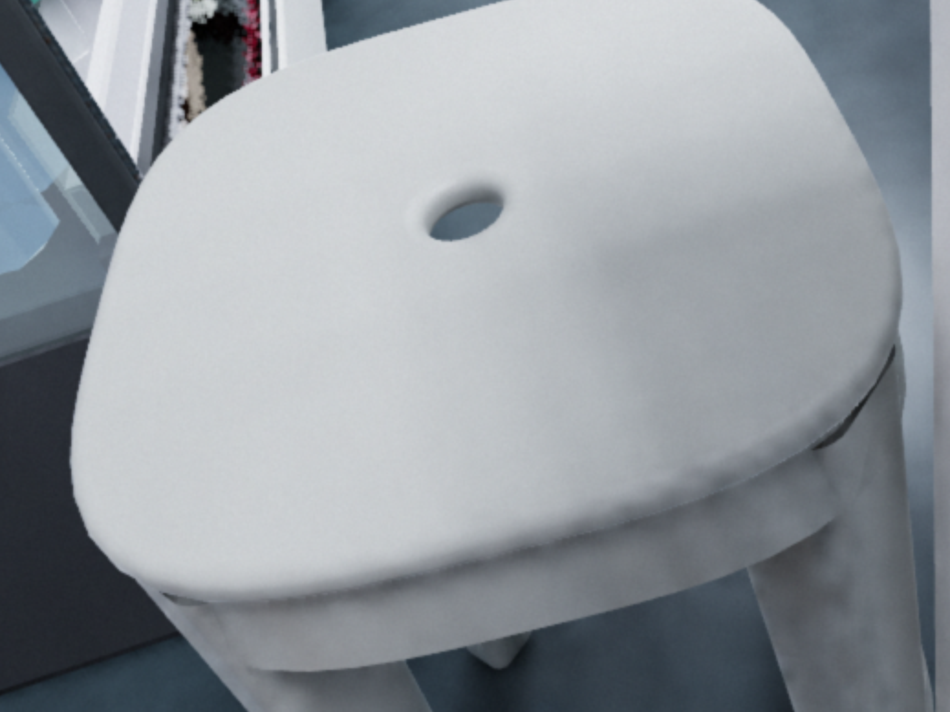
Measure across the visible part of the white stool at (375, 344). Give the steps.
Physical span ≈ 25.7 cm
Endpoints: (87, 344), (902, 344)
Apparent span = 902 - 87 = 815 px
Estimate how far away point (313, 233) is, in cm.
38.4
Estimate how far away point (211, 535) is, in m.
0.299
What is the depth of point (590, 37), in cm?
43.4
